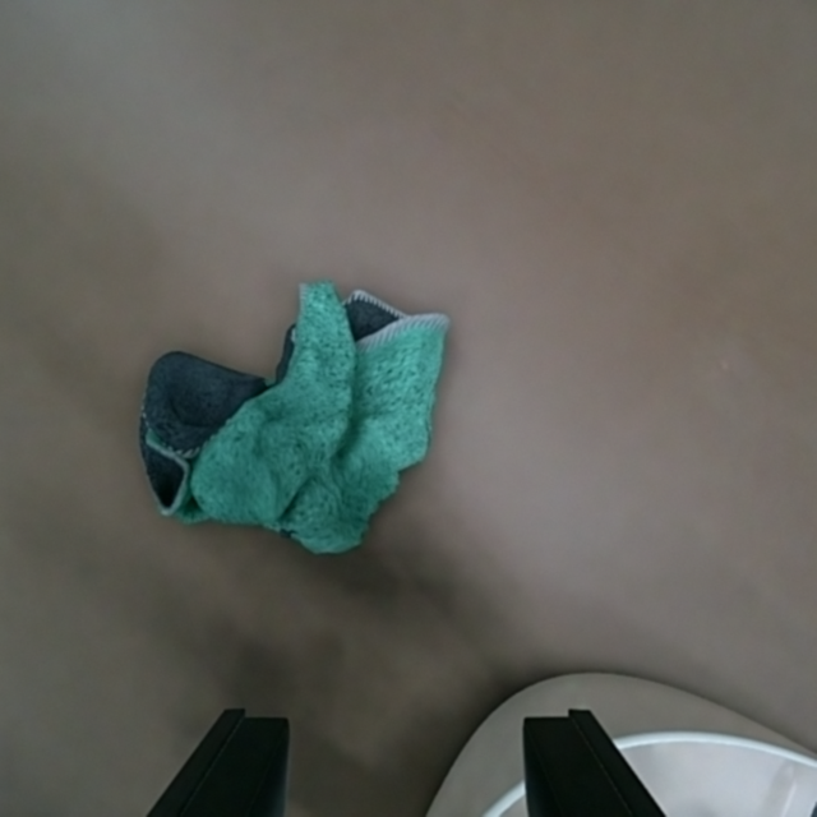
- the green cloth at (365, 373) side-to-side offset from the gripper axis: left by 20 millimetres
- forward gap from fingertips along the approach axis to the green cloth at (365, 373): 84 millimetres
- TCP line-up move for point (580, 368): right by 90 millimetres, up by 111 millimetres
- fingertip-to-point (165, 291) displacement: left by 128 millimetres, up by 152 millimetres, forward by 103 millimetres
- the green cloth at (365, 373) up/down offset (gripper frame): up by 104 millimetres
